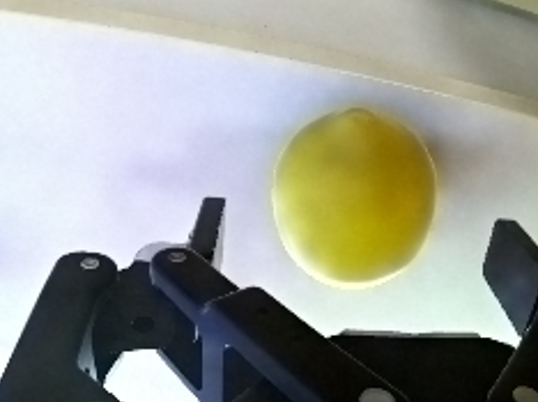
Could you tell me whether the yellow lemon would fit into a gap 40mm wide? no
Need depth of the yellow lemon from the camera. 169mm
